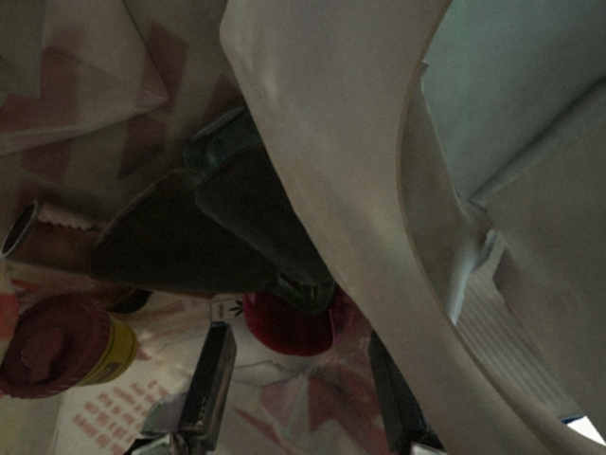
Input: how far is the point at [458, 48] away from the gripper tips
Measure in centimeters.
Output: 14.3 cm.
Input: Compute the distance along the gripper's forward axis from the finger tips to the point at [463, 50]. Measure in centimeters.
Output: 7.8 cm.
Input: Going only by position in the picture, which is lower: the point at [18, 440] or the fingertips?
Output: The point at [18, 440].
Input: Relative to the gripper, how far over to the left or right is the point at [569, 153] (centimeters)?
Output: 8.0 cm to the right.
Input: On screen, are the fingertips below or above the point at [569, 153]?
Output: Below.
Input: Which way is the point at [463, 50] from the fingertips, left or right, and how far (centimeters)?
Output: 7.5 cm to the right.
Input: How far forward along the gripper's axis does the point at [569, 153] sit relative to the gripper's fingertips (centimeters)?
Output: 0.8 cm.
